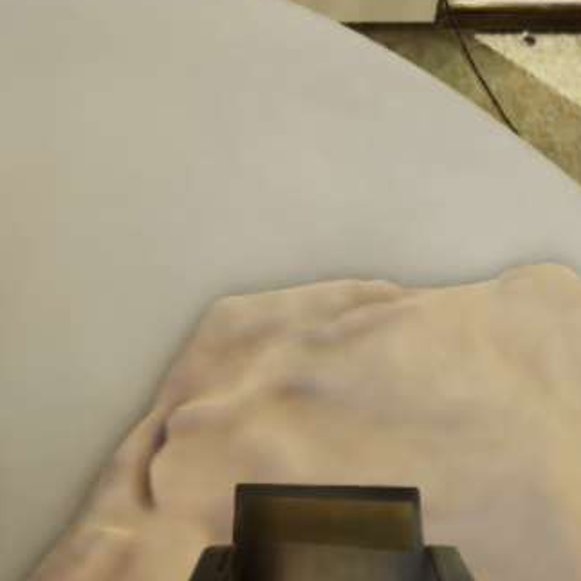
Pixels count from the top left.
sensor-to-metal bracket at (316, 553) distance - 10.6 centimetres
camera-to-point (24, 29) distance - 39.2 centimetres
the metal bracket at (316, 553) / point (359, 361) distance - 11.1 centimetres
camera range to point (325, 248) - 26.0 centimetres
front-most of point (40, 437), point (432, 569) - point (432, 569)
